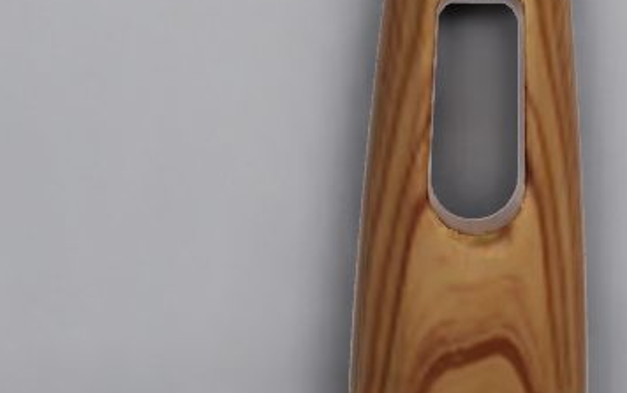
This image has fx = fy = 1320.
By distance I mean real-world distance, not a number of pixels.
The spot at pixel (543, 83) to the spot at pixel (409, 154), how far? 1.4 centimeters or so.
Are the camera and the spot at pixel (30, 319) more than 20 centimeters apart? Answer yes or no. No
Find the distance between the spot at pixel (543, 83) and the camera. Looks like 12.0 centimeters.
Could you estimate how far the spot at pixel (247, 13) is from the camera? I'd estimate 13.4 centimeters.
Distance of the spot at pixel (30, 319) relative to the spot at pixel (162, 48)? Straight line: 3.2 centimeters.
